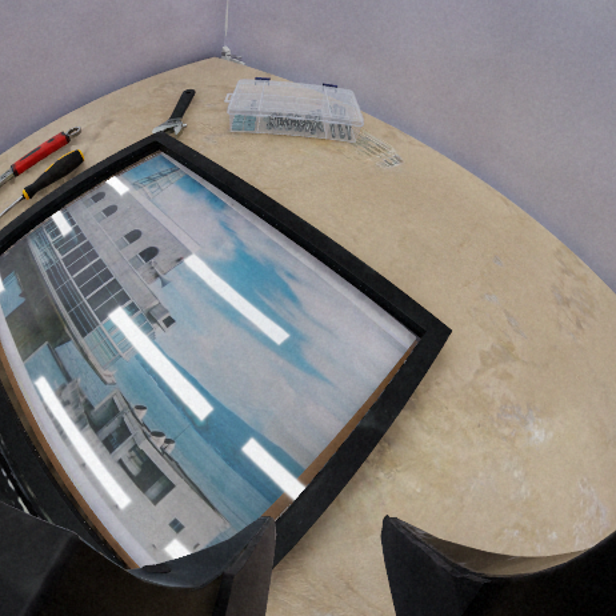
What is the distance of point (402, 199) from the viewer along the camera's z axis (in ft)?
1.36

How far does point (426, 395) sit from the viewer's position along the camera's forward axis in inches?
10.92

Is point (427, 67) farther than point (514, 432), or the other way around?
point (427, 67)

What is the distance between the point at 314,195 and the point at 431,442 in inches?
11.85

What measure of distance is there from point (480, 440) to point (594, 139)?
0.47 metres

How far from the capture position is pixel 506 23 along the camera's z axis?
30.7 cm

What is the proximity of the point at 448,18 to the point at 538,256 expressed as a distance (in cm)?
40.3

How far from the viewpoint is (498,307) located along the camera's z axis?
1.132 feet

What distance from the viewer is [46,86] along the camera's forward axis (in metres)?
0.40

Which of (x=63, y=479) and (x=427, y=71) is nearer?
(x=63, y=479)

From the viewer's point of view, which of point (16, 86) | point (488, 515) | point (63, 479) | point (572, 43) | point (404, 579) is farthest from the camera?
point (16, 86)

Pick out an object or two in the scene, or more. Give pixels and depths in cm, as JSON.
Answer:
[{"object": "clear plastic organizer box", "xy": [312, 108], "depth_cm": 44.2}, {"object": "black handled adjustable wrench", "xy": [179, 126], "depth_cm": 43.0}]

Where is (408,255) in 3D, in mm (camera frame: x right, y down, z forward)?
(113, -60, 363)

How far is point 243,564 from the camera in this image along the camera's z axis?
6.0 centimetres

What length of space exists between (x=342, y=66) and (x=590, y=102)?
44.9 centimetres

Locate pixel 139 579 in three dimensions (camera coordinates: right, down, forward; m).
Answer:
(-0.019, 0.029, 0.025)

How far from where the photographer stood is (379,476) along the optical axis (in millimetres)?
236

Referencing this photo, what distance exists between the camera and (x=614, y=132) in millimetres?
300
